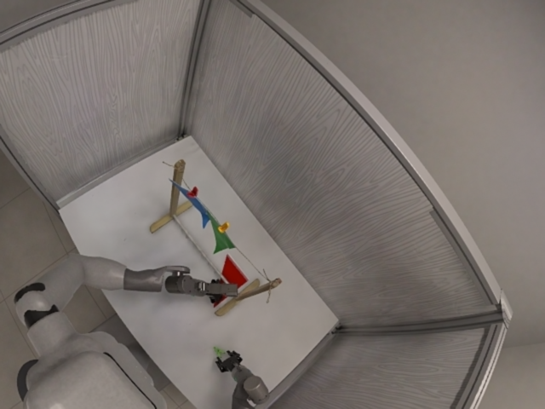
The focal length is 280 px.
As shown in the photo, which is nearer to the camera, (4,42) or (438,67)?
(4,42)

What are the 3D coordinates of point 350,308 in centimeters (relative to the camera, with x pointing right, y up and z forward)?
(31.7, -42.1, 105.9)

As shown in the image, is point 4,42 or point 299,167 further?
point 299,167

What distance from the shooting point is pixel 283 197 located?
98.9 cm

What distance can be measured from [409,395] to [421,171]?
0.574 metres

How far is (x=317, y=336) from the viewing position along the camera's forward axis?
43.26 inches

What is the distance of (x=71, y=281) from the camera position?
0.537 metres

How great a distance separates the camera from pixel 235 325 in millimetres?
1008

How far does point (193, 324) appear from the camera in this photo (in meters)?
0.955

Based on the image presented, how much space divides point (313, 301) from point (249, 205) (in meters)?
0.503

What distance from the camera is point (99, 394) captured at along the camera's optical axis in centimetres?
23.0

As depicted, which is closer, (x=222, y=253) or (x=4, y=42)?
(x=4, y=42)

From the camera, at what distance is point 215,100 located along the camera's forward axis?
38.03 inches

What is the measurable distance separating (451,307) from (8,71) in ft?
4.308

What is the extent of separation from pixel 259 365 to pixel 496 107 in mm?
1774

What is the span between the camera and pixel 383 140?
1.854 feet

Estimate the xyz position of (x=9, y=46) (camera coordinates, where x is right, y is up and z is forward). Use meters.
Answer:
(-0.581, 0.349, 0.350)
